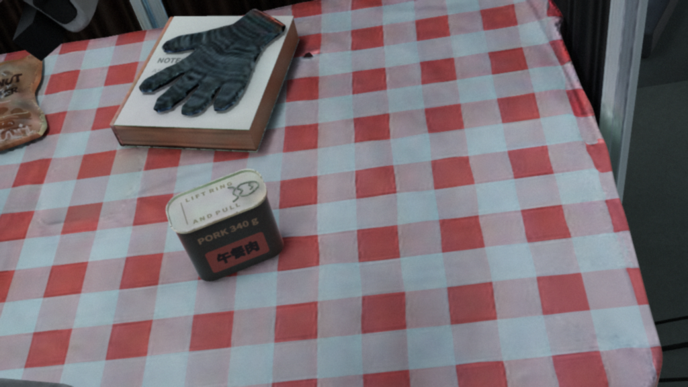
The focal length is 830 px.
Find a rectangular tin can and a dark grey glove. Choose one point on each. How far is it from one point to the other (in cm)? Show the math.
Rectangular tin can: pixel (224, 238), depth ≈ 77.8 cm
Dark grey glove: pixel (222, 68), depth ≈ 96.7 cm
Offset in the image plane ≈ 19.0 cm
Depth offset = 96.7 - 77.8 = 18.9 cm
Straight-line distance = √(offset in the image plane² + depth offset²) = √(19.0² + 18.9²) = 26.8 cm
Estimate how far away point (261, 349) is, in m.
0.755
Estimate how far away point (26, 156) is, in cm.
99.2
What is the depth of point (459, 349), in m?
0.720
